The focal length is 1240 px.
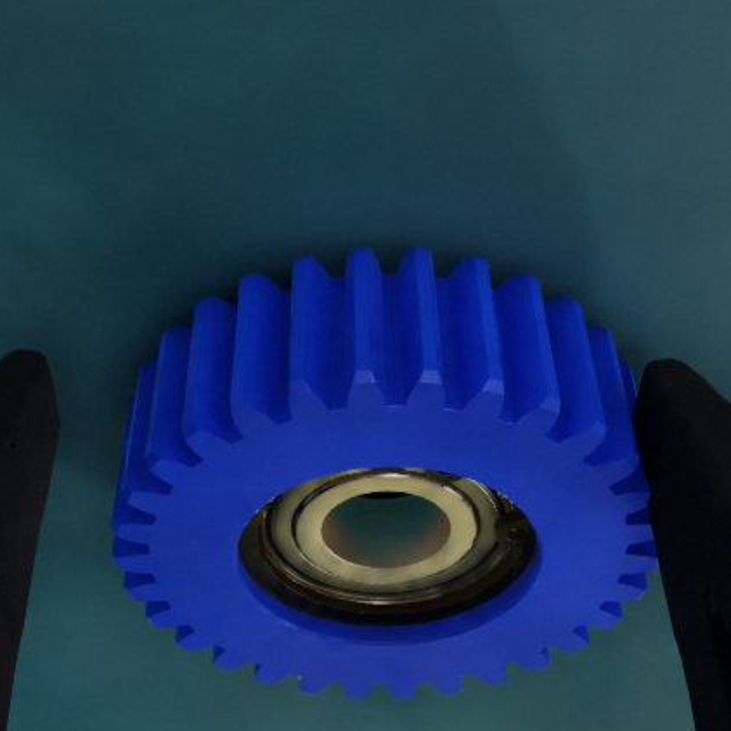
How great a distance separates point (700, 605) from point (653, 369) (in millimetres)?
25

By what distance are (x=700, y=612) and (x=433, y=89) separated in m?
0.058

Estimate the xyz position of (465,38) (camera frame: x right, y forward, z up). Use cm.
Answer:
(0.9, 11.7, 3.1)

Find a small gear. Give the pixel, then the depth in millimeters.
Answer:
[248,579], 149 millimeters

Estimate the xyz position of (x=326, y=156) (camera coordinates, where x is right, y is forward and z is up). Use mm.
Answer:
(-4, 127, 22)

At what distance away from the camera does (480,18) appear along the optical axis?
116 millimetres

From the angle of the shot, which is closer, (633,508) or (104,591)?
(633,508)

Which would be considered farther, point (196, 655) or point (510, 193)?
point (196, 655)

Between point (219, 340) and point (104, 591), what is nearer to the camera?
point (219, 340)

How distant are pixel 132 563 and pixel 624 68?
3.04 inches

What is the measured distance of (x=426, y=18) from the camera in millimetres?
116

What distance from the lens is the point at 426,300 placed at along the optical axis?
12.9 cm

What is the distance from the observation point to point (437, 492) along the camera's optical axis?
0.466 feet

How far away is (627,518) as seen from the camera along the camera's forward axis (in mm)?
140

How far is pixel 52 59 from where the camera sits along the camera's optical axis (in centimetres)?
11.8

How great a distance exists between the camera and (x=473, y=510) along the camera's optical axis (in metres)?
0.145

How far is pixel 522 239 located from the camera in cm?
13.6

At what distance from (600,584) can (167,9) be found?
82mm
